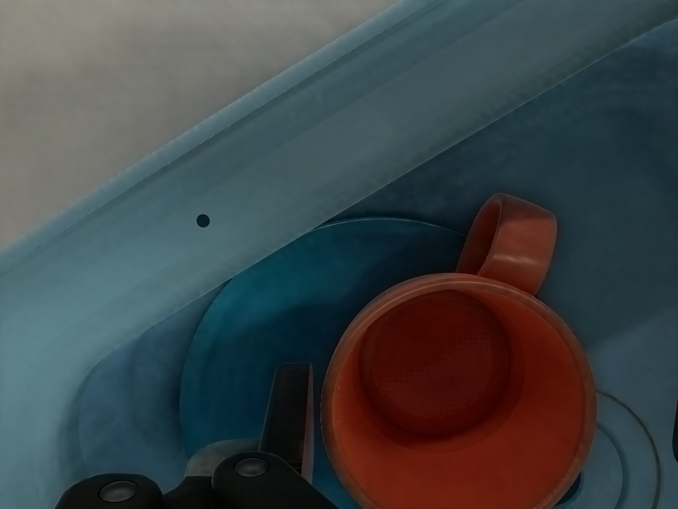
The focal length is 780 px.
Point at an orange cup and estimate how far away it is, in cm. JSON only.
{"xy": [487, 418], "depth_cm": 20.3}
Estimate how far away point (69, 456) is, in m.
0.161
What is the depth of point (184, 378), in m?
0.197
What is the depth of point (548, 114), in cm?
19.5
